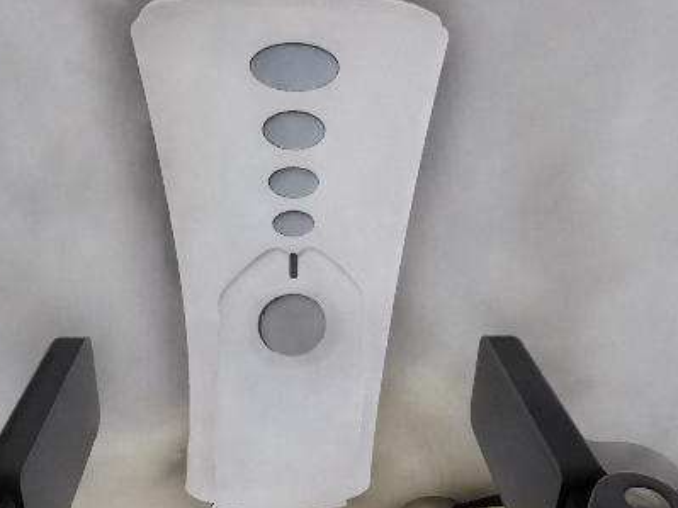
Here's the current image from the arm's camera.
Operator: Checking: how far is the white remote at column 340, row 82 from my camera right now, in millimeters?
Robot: 119 mm
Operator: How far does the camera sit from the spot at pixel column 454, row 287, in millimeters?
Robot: 171 mm
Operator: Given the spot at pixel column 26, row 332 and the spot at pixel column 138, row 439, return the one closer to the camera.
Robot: The spot at pixel column 26, row 332
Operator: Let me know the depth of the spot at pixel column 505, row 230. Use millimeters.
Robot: 168 mm
